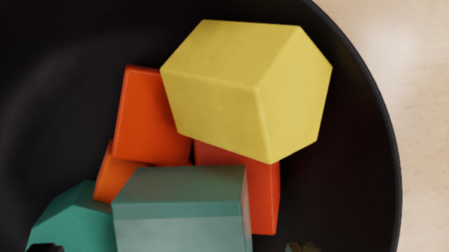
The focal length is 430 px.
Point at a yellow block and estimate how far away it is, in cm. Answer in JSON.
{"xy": [251, 109], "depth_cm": 11.5}
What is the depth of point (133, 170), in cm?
15.8
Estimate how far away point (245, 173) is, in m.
0.146
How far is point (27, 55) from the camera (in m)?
0.165
